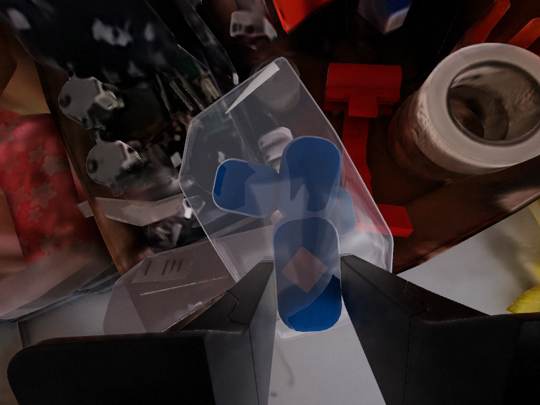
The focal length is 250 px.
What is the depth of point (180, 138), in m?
0.164
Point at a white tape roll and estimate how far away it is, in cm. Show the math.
Location: (471, 157)
Opposite edges: (474, 44), (474, 175)
Apparent size = 175 - 44 = 131 px
True size ≈ 7.8 cm
Depth = focal length * true size / apparent size = 250 * 7.8 / 131 = 14.9 cm
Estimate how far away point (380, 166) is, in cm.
21.3
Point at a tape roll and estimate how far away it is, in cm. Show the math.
Location: (469, 99)
Opposite edges: (460, 87), (506, 134)
Apparent size = sqrt((506 - 460)^2 + (134 - 87)^2) = 66 px
True size ≈ 4.4 cm
Depth = focal length * true size / apparent size = 250 * 4.4 / 66 = 16.7 cm
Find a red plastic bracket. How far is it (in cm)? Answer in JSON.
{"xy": [357, 91], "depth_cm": 20.3}
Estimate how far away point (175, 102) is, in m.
0.164
